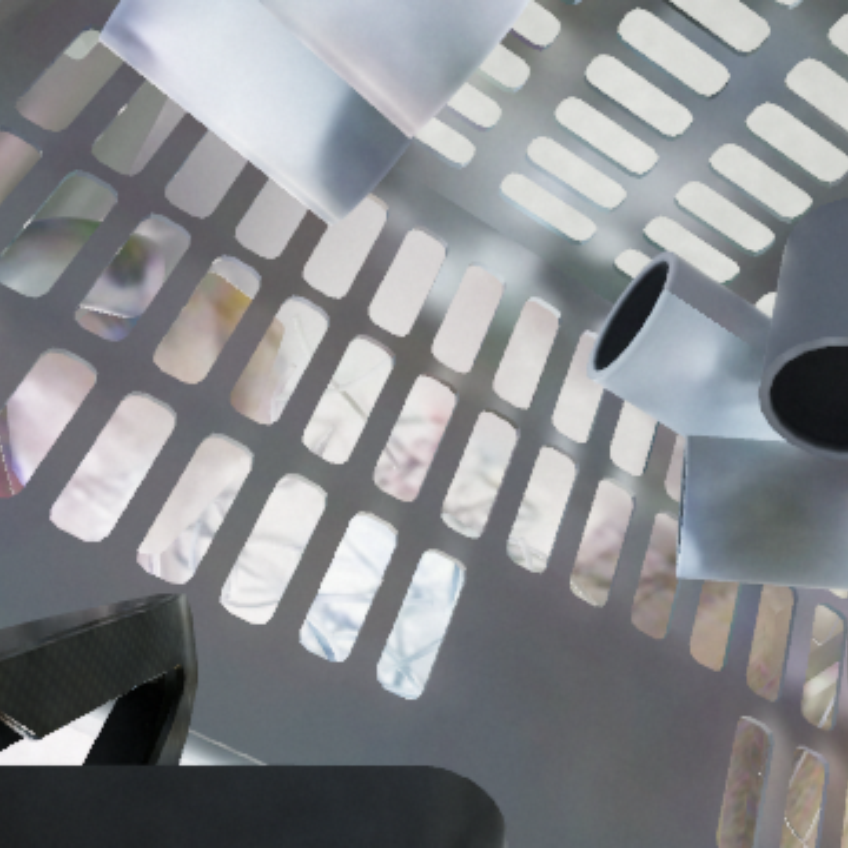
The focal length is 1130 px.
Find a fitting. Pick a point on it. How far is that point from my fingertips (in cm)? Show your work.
Where the fingertips would meet: pixel (527, 645), depth ≈ 15.7 cm
Fitting: pixel (816, 533), depth ≈ 27.8 cm
Ahead = object depth - fingertip depth = 27.8 - 15.7 = 12.1 cm
Right of the fingertips ≈ 6.7 cm
Down from the fingertips ≈ -0.4 cm
Total distance = sqrt(ahead^2 + right^2 + down^2) = sqrt(12.1^2 + 6.7^2 + (-0.4)^2) = 13.8 cm
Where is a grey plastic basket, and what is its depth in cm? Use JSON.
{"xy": [566, 769], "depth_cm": 26.5}
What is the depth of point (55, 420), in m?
1.036
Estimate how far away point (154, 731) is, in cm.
14.3
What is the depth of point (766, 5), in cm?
26.0
